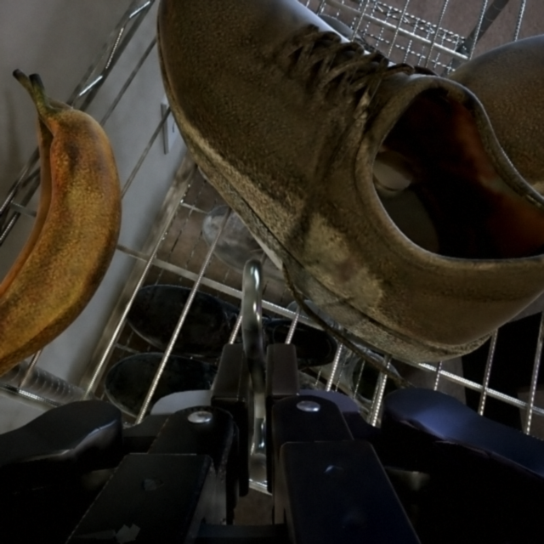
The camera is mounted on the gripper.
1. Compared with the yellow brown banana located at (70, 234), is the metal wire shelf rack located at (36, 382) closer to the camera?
No
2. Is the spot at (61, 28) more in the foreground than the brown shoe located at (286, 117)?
No
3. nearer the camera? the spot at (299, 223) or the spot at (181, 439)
The spot at (181, 439)
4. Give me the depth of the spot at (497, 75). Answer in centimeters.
28.7 centimeters
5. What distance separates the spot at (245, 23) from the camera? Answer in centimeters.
25.7 centimeters
